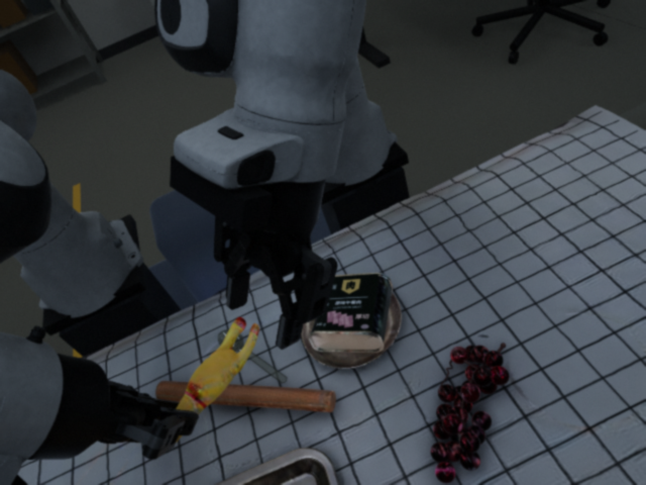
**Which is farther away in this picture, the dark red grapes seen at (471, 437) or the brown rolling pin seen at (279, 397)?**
brown rolling pin

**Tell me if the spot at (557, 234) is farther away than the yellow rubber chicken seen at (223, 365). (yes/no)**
Yes.

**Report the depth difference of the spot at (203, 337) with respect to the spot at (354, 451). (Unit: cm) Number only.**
17.3

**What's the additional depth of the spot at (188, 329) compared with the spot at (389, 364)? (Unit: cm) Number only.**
12.9

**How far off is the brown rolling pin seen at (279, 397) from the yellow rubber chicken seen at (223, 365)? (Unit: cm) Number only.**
11.9

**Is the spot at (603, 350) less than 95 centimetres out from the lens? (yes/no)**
Yes.

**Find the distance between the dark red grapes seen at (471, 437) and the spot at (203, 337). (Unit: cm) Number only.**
39.9

